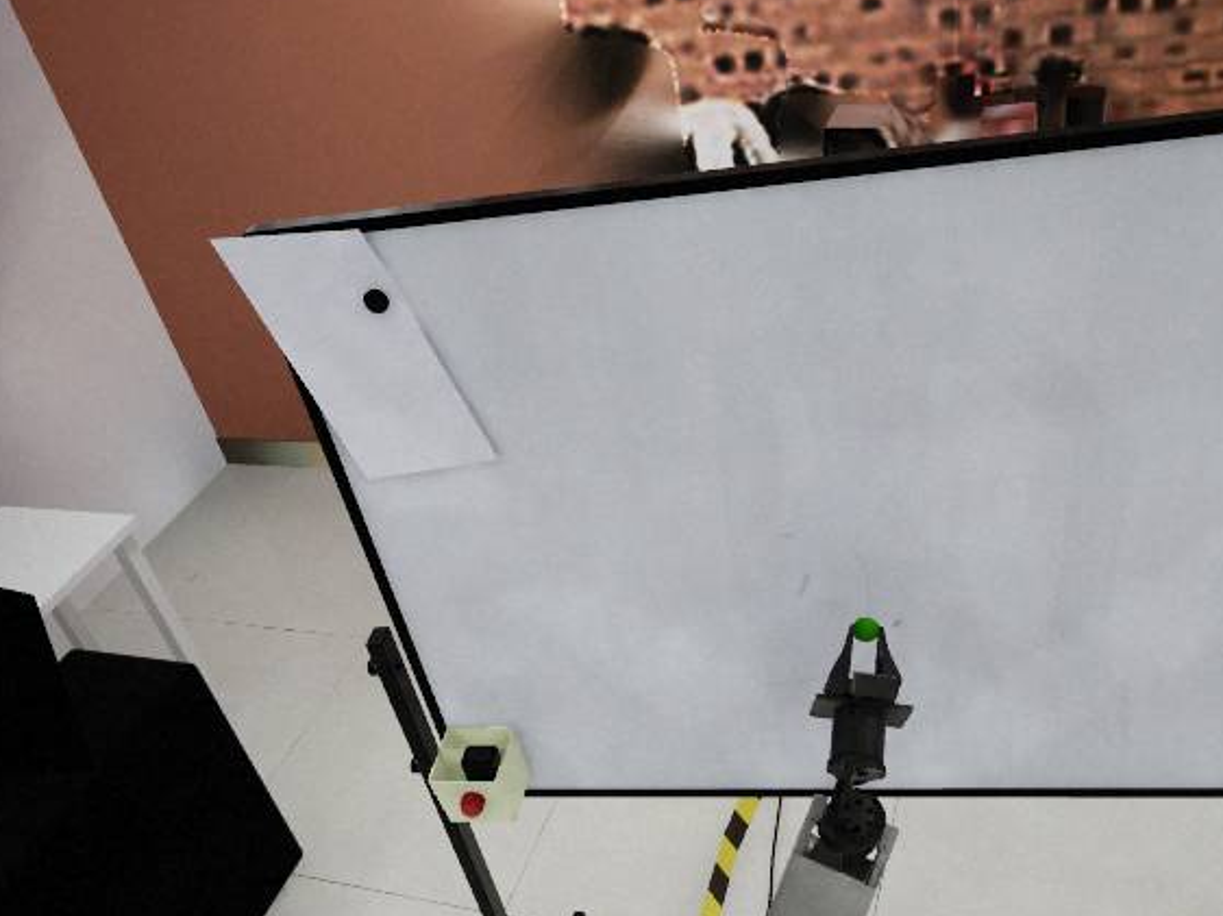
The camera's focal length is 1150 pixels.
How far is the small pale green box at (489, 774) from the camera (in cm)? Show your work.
Real span ≈ 14.8 cm
Opposite edges: (428, 774), (528, 774)
Span in the image = 528 − 428 = 100 px
Depth = focal length × real span ÷ span in the image = 1150 × 14.8 ÷ 100 = 170.2 cm
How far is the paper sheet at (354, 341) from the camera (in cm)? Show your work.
Real span ≈ 30.4 cm
Opposite edges: (284, 235), (437, 467)
Span in the image = √((437 − 284)² + (467 − 235)²) = 278 px
Depth = focal length × real span ÷ span in the image = 1150 × 30.4 ÷ 278 = 125.8 cm
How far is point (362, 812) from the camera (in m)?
2.88
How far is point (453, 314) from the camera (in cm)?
122.4
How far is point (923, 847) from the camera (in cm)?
251.7
